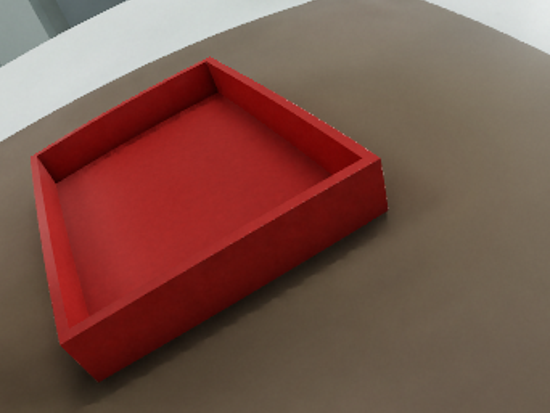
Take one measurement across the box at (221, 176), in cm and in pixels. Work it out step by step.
Actual size ≈ 21.6 cm
Edges: (47, 279), (319, 119)
Size in the image = sqrt((319 - 47)^2 + (279 - 119)^2) = 316 px
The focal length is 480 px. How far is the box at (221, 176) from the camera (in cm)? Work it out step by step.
Distance = focal length * actual size / size in the image = 480 * 21.6 / 316 = 32.8 cm
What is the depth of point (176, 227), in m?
0.36
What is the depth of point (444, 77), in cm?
38.7
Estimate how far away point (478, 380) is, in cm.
20.7
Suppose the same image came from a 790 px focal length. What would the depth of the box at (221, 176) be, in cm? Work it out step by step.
Distance = focal length * actual size / size in the image = 790 * 21.6 / 316 = 54.0 cm
